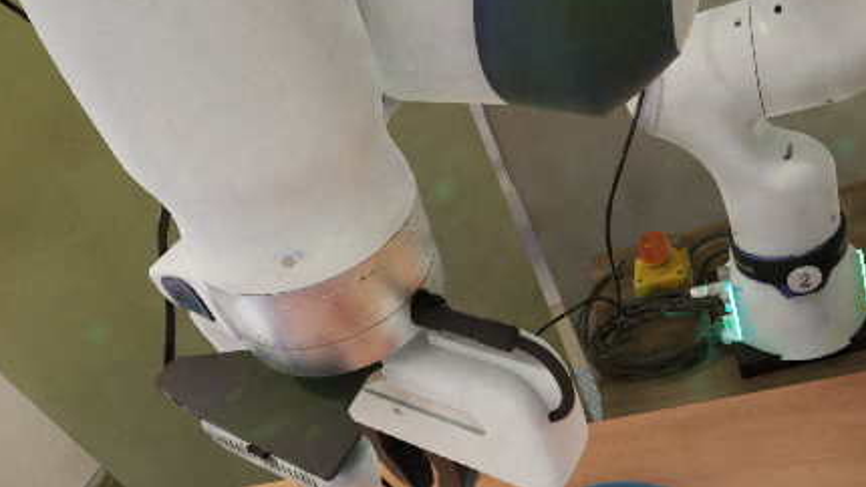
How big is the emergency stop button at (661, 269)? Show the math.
True span: about 8.3 cm
Edges: (655, 231), (665, 291)
Span in pixels = sqrt((665 - 655)^2 + (291 - 231)^2) = 61 px
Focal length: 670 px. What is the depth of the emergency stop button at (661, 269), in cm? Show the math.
Depth = focal length * true span / span in pixels = 670 * 8.3 / 61 = 91.2 cm
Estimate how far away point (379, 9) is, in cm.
22.3
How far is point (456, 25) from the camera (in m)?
0.22
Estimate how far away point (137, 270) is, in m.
1.04
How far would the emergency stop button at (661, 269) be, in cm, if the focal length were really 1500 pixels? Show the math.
Depth = focal length * true span / span in pixels = 1500 * 8.3 / 61 = 204.1 cm
